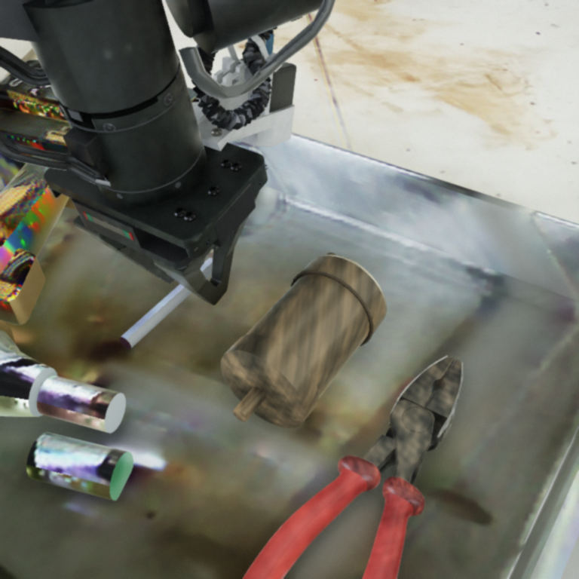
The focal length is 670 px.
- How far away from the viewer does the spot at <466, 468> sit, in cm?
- 32.5 cm
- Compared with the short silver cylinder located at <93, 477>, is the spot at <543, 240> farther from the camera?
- yes
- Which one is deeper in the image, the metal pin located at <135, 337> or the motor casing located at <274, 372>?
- the metal pin
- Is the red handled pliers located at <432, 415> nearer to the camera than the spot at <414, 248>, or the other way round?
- the red handled pliers located at <432, 415>
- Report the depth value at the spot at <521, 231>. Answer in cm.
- 39.1 cm
